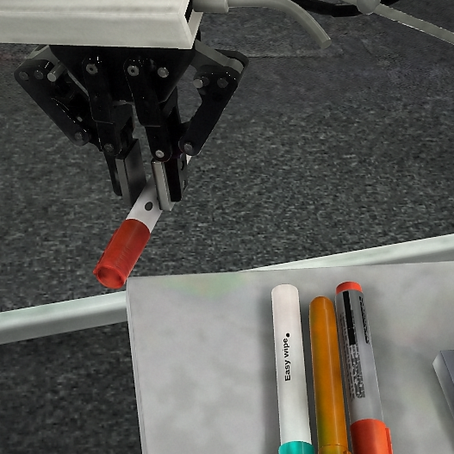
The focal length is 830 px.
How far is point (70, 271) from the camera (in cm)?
145.7
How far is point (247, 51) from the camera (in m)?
1.92
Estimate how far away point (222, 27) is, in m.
1.97
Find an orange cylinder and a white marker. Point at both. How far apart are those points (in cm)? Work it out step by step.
Orange cylinder: at (329, 378), depth ≈ 46.3 cm
White marker: at (289, 419), depth ≈ 44.4 cm
Difference in the image plane ≈ 3.2 cm
Depth difference = 46.3 - 44.4 = 1.9 cm
Distance = √(difference in the image plane² + depth difference²) = √(3.2² + 1.9²) = 3.7 cm
